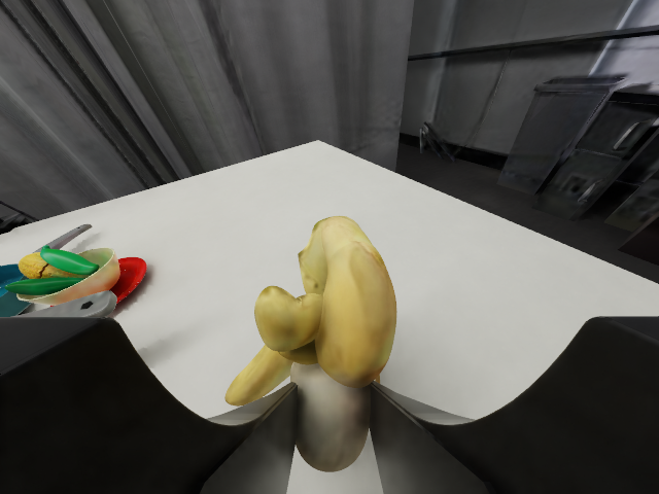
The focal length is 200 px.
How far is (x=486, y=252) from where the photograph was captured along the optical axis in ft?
0.776

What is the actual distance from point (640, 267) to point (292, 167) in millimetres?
1832

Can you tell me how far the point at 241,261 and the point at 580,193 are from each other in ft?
6.477

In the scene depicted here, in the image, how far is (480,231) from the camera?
26.4 centimetres

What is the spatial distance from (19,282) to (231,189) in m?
0.301

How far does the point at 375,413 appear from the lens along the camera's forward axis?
0.274ft

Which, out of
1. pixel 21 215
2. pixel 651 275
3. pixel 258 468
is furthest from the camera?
pixel 651 275

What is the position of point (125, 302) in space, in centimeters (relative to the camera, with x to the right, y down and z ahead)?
(-24.7, 6.7, 23.8)

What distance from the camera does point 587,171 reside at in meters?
1.169

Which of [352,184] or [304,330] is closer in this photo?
[304,330]

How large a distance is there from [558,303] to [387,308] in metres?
0.220

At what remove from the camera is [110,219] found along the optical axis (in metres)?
0.391

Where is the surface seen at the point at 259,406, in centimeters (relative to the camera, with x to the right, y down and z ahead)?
(-2.1, 4.8, 6.0)

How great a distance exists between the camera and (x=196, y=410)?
154 millimetres

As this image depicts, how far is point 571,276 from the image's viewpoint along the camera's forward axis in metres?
0.203

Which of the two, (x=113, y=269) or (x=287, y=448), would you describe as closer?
(x=287, y=448)

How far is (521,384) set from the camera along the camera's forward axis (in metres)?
0.145
